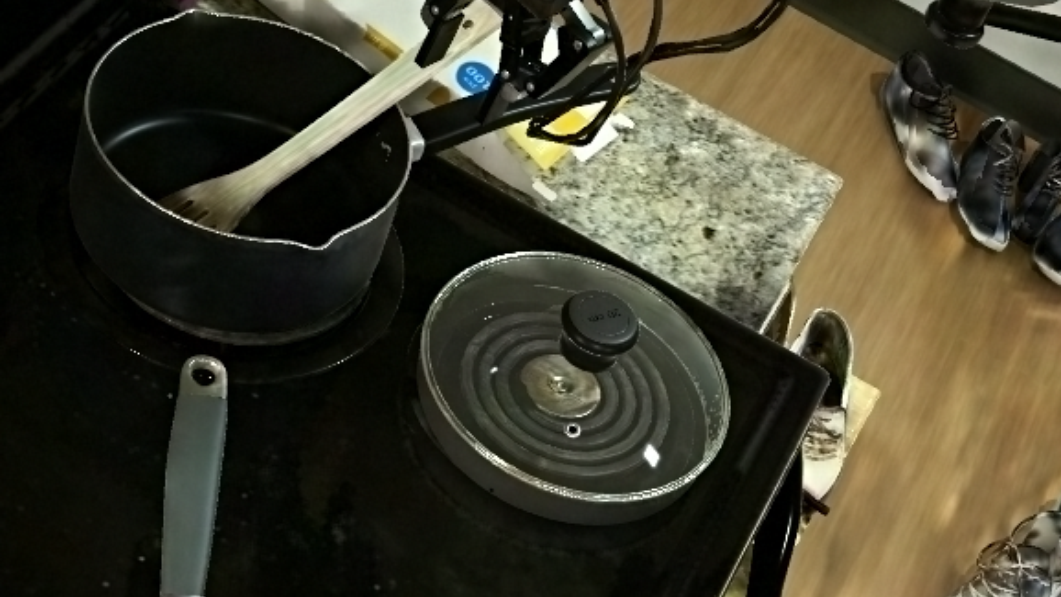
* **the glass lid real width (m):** 0.2
